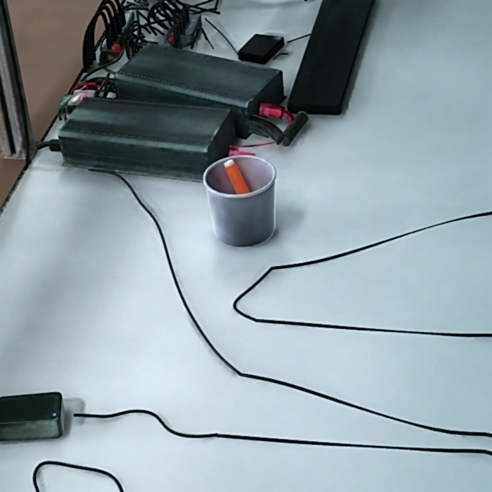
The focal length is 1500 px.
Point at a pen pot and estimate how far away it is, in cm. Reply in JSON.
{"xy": [240, 217], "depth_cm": 202.0}
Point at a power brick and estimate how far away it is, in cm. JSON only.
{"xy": [42, 409], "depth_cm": 179.7}
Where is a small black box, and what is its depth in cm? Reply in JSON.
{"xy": [264, 45], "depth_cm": 246.2}
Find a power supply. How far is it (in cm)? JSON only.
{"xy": [110, 131], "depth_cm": 223.5}
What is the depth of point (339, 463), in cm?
170.6
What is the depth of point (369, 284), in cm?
195.8
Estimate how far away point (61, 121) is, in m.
2.386
